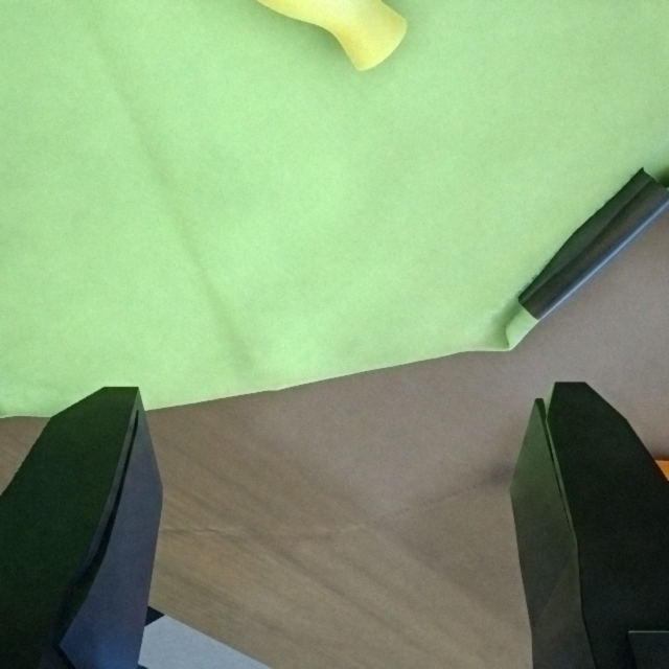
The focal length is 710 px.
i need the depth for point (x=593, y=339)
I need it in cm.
23.3 cm.
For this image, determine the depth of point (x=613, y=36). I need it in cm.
17.2 cm.
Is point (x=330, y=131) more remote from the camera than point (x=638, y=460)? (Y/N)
Y.
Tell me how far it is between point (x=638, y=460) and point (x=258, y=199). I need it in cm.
13.2 cm.
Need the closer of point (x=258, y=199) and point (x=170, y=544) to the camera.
Point (x=258, y=199).
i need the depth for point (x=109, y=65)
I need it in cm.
17.1 cm.
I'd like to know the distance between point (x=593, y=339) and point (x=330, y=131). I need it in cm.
11.3 cm.
